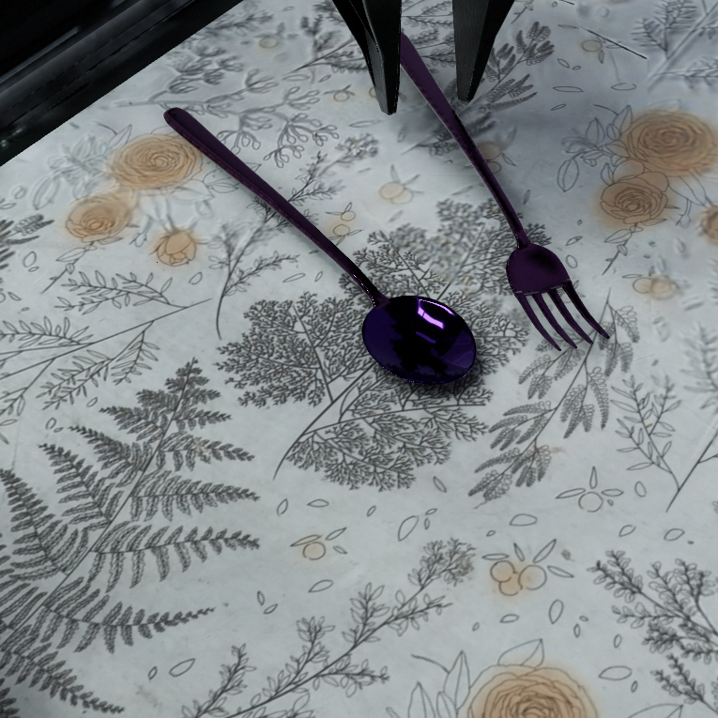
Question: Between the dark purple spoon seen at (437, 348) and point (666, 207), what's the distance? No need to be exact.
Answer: 5 inches

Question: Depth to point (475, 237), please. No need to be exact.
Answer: 22 inches

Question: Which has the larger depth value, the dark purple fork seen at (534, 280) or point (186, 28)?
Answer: point (186, 28)

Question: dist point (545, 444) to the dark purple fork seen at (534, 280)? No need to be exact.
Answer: 3 inches

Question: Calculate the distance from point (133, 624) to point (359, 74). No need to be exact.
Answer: 12 inches

